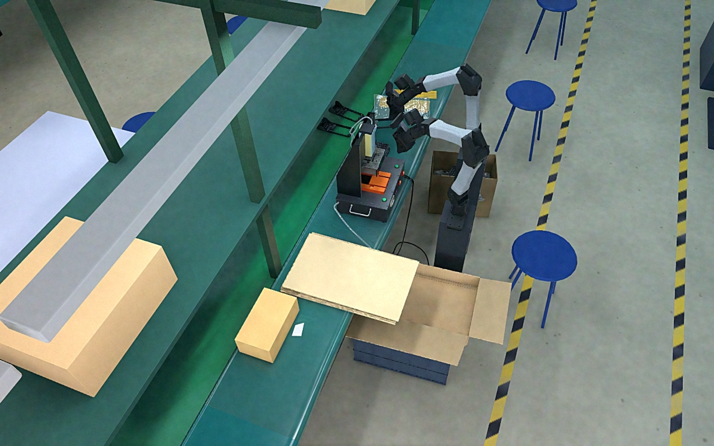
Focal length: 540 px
What's farther from the viewpoint: the blue stool at (551, 260) or the carton at (261, 326)?
=> The blue stool
Could you work out the distance between the blue stool at (551, 260) and the black press machine at (357, 177)? No need to be exact.
=> 4 feet
What is the distance between the camera and the cardboard sheet at (350, 271)? No need to be exact.
=> 7 feet
I need to know which is nearer the camera, point (203, 200) or the black press machine at (357, 177).
=> Point (203, 200)
How far is it from point (203, 200) over to the cardboard sheet at (350, 271)? No need to be exact.
=> 2 feet
Point (250, 319) and point (314, 64): distance? No need to be exact.
=> 4 feet
